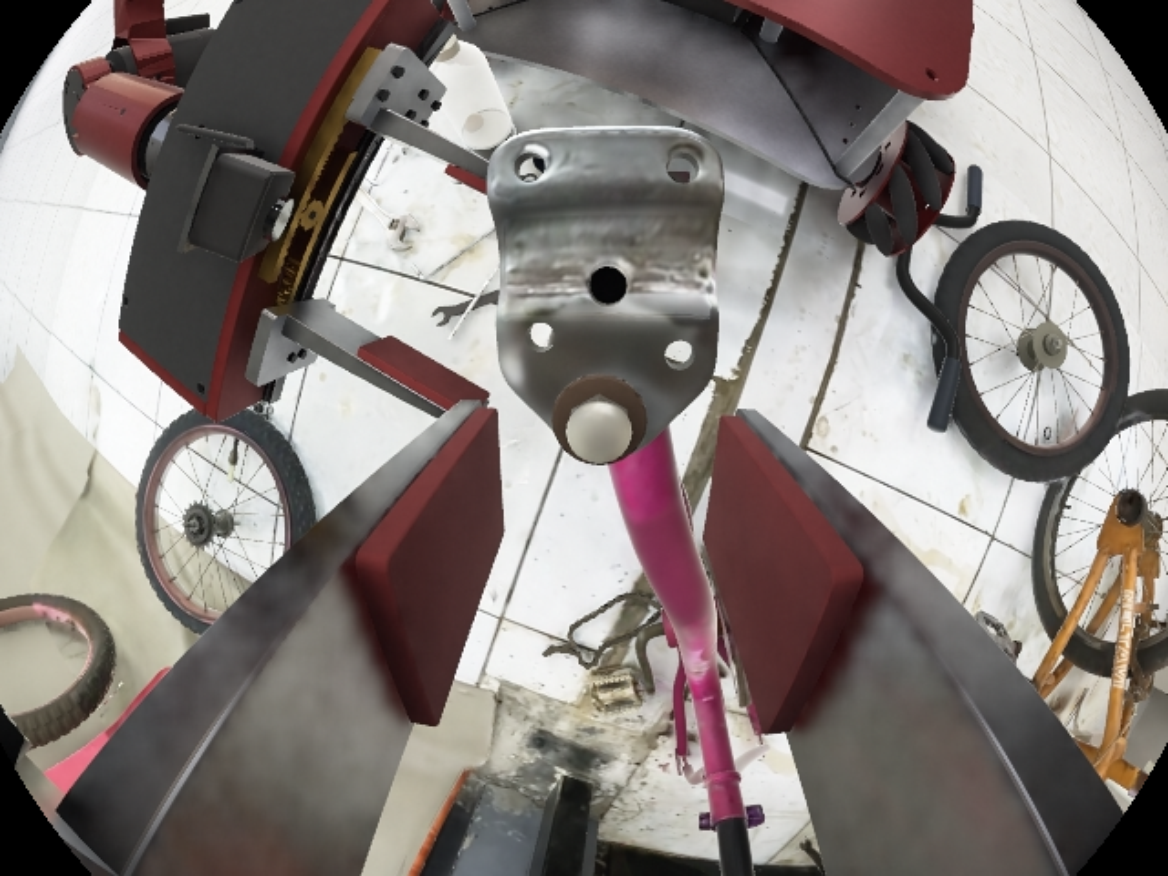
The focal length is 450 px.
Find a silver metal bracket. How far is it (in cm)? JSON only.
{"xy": [590, 208], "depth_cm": 9.0}
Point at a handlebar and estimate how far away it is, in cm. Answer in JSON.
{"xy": [940, 415], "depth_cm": 45.2}
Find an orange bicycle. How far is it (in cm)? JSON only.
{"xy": [1052, 603], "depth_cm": 40.0}
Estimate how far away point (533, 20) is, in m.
0.375
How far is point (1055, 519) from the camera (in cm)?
46.0
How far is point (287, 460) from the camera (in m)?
0.567
